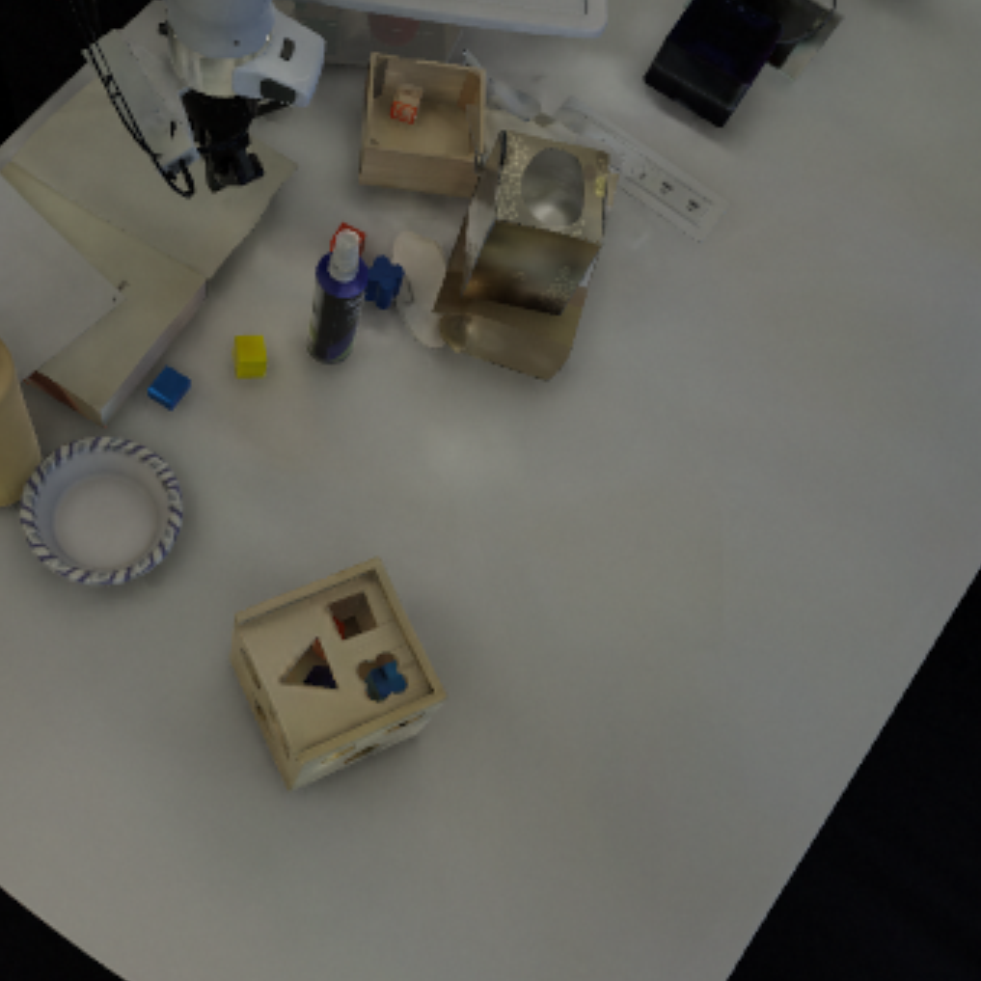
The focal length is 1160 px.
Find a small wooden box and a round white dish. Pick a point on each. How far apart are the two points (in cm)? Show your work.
Small wooden box: at (444, 114), depth ≈ 136.0 cm
Round white dish: at (99, 531), depth ≈ 113.0 cm
Gap in the image plane ≈ 60.5 cm
Depth gap = 136.0 − 113.0 = 23.0 cm
Straight-line distance = √(gap in the image plane² + depth gap²) = √(60.5² + 23.0²) = 64.7 cm
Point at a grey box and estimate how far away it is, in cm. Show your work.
Position in the image: (507, 241)
Edge pixels: (520, 306), (554, 141)
Apparent size = √((554 − 520)² + (306 − 141)²) = 168 px
Physical size ≈ 16.4 cm
Distance = focal length × physical size ÷ apparent size = 1160 × 16.4 ÷ 168 = 113.2 cm
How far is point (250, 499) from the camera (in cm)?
116.5
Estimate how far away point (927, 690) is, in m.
2.047
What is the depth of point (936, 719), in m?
2.031
